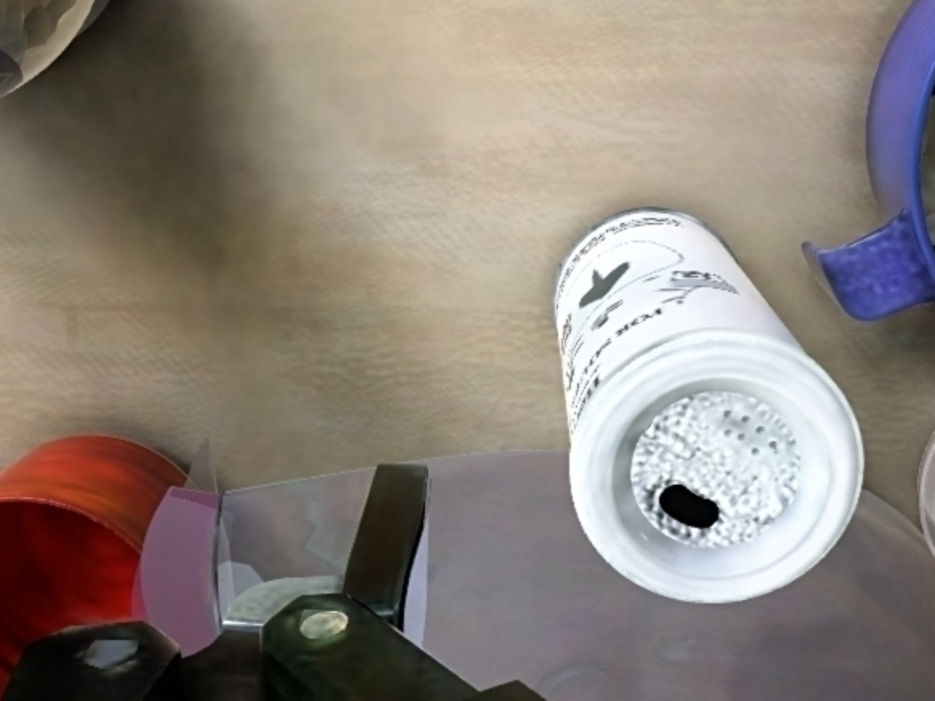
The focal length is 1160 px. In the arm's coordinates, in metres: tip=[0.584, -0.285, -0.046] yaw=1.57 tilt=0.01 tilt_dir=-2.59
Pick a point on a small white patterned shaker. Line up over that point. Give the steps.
Small white patterned shaker: pixel (658, 332)
Going straight down, the gripper lands at: (696, 424)
Error right in the image ≈ -0.006 m
Error up in the image ≈ 0.013 m
Image right, in the arm's axes = (cos(yaw), sin(yaw)) = (cos(1.57), sin(1.57)) = (0.001, 1.000)
Image up, in the arm's axes = (-sin(yaw), cos(yaw)) = (-1.000, 0.001)
Move = error right × image right + error up × image up = -0.006 × (0.001, 1.000) + 0.013 × (-1.000, 0.001) = (-0.013, -0.006) m
New position = tip + move = (0.584, -0.285) + (-0.013, -0.006) = (0.571, -0.291) m
Length of the move = √((-0.013)² + (-0.006)²) = 0.014 m
Lined up already (within 0.02 m)? 0.014 < 0.02, so yes
